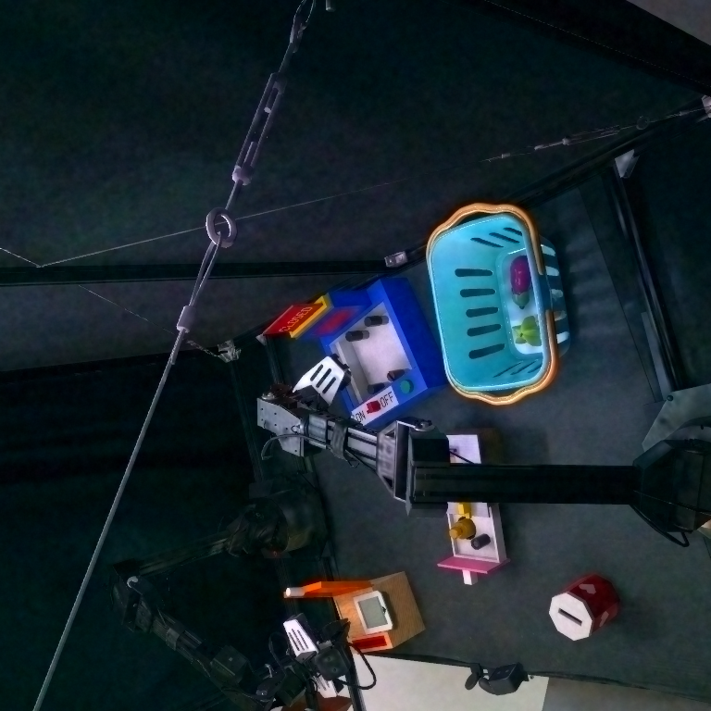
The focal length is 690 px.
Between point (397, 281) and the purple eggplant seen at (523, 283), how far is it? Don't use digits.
twenty-six centimetres

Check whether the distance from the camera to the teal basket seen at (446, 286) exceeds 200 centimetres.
nope

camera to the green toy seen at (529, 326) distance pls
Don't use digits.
one hundred six centimetres

